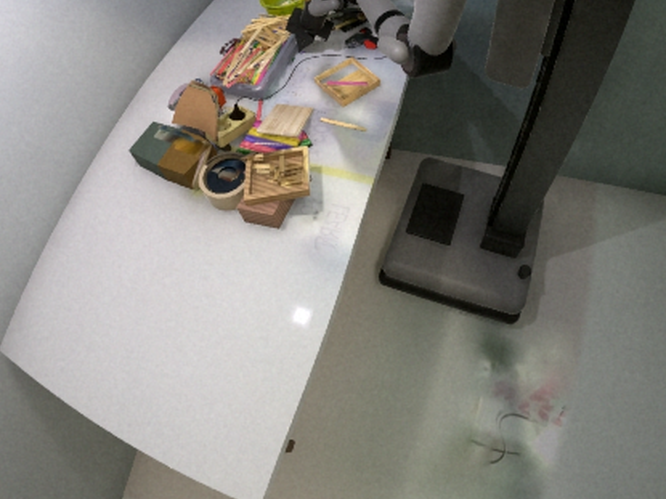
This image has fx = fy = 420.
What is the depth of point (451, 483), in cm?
103.0
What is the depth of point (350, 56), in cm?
99.0
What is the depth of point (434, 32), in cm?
55.5
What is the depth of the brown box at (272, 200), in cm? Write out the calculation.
Real size ≈ 13.7 cm
Edges: (270, 227), (277, 151)
Apparent size = √((277 − 270)² + (227 − 151)²) = 76 px
Distance = focal length × real size ÷ apparent size = 420 × 13.7 ÷ 76 = 75.7 cm
